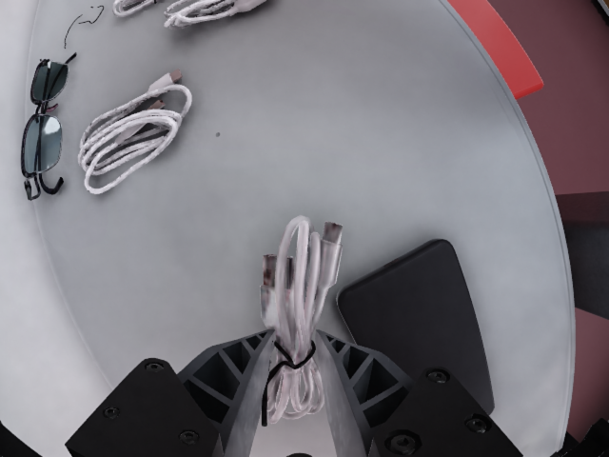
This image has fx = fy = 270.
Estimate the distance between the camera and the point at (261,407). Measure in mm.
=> It's roughly 72 millimetres from the lens.
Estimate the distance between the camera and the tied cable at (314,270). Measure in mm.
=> It's roughly 94 millimetres from the lens.
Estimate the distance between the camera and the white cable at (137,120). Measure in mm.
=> It's roughly 129 millimetres from the lens.
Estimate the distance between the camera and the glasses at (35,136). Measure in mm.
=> It's roughly 127 millimetres from the lens.
